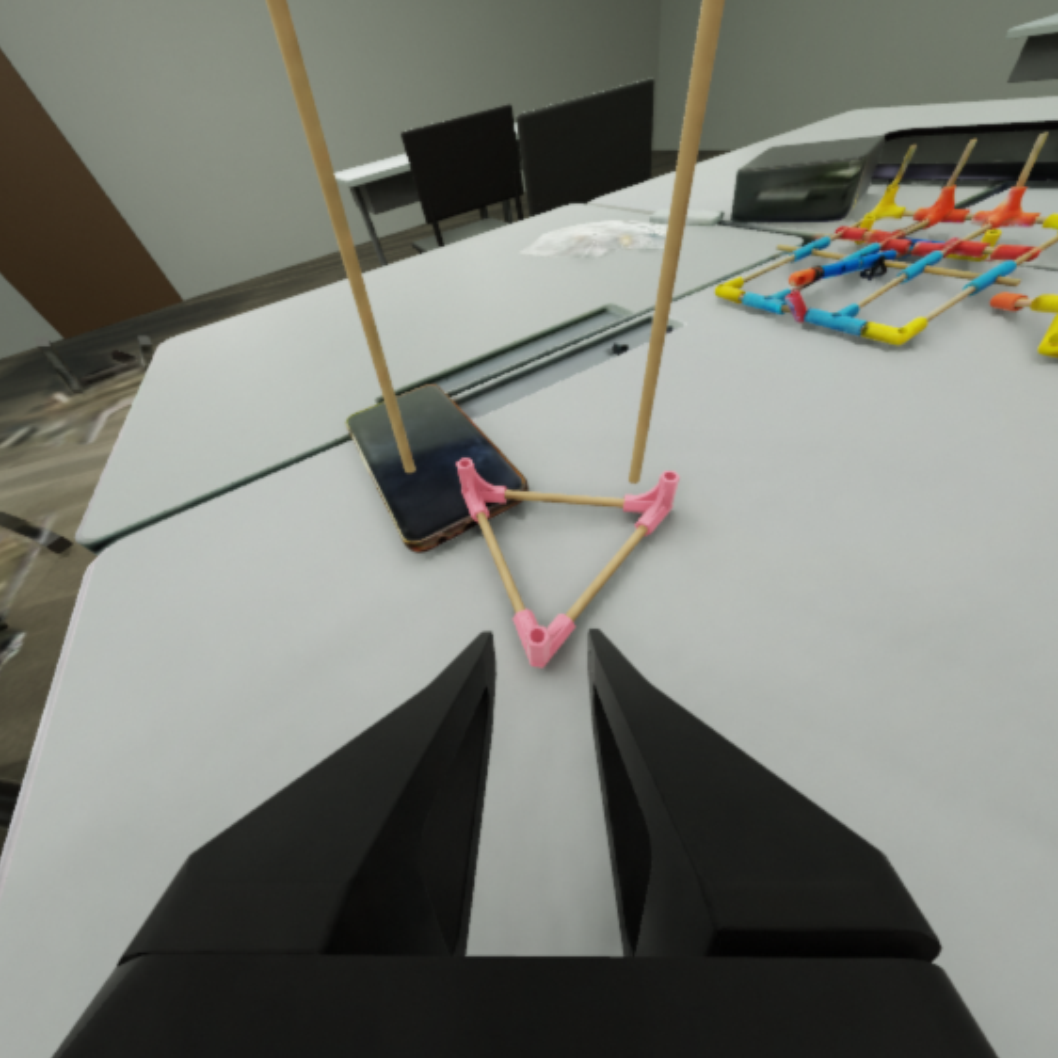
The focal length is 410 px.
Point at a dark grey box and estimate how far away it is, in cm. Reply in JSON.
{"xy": [846, 170], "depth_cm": 42.4}
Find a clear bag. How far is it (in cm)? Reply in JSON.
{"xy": [603, 238], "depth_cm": 51.9}
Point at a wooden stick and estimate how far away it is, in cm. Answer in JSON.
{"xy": [678, 208], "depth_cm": 11.3}
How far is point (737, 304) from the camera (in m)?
0.361
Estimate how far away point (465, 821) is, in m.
0.087
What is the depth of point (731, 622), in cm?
17.1
